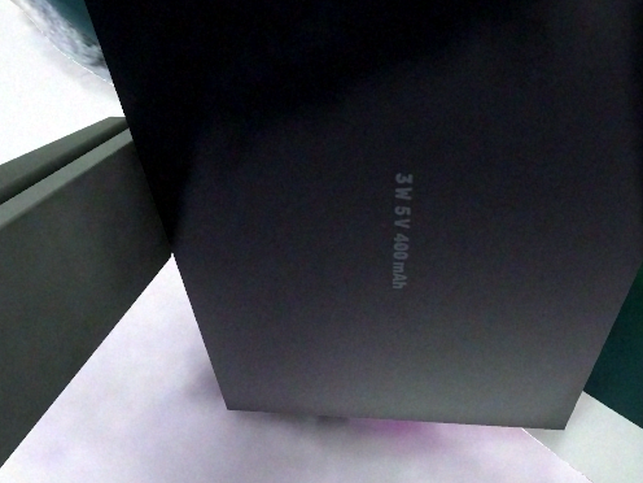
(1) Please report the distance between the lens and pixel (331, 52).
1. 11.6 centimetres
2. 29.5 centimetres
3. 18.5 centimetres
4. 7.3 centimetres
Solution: 4. 7.3 centimetres
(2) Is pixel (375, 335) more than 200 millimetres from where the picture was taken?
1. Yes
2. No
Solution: 2. No
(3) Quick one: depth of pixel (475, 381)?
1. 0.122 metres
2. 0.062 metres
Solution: 1. 0.122 metres
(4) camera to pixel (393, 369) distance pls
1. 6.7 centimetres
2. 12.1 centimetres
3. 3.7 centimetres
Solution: 2. 12.1 centimetres
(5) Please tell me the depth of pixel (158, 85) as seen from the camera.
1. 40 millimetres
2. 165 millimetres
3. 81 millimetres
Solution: 3. 81 millimetres
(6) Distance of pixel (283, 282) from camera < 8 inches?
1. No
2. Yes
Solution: 2. Yes
